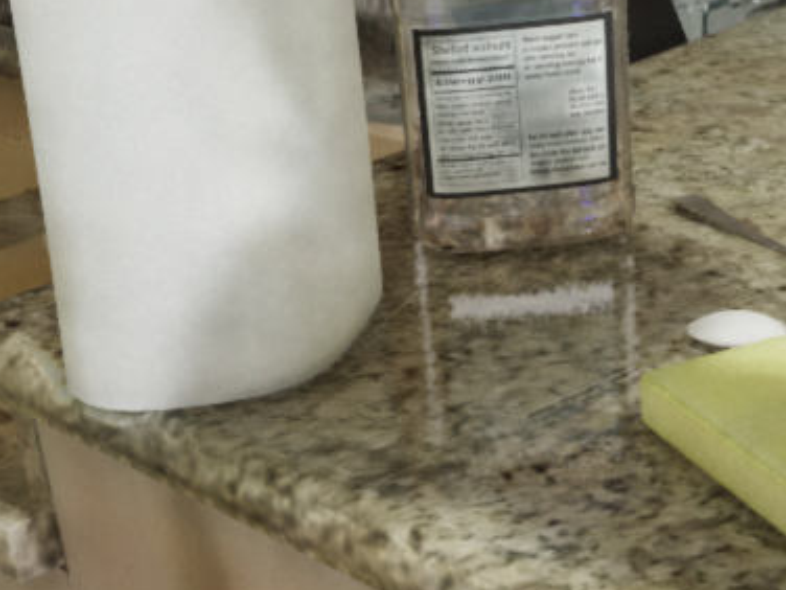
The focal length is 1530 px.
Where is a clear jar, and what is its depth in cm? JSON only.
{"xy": [525, 174], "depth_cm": 75.4}
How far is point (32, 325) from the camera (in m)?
0.739
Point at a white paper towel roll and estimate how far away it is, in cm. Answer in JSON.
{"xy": [155, 258], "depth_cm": 61.9}
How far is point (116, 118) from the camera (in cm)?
60.1
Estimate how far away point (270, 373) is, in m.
0.645
